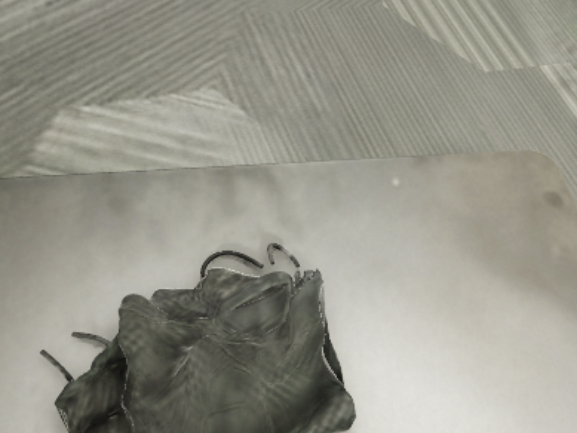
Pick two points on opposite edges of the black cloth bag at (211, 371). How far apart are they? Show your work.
Physical span ≈ 12.6 cm
Edges: (61, 415), (330, 338)
Apparent span = √((330 − 61)² + (415 − 338)²) = 280 px
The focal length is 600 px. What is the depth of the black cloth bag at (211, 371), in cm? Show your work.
Distance from the camera = focal length × physical span / apparent span = 600 × 12.6 / 280 = 27.0 cm
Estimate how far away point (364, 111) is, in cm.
159.0
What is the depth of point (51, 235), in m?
0.334
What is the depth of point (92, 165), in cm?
133.4
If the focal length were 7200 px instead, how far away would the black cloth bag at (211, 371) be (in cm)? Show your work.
Distance from the camera = focal length × physical span / apparent span = 7200 × 12.6 / 280 = 324.0 cm
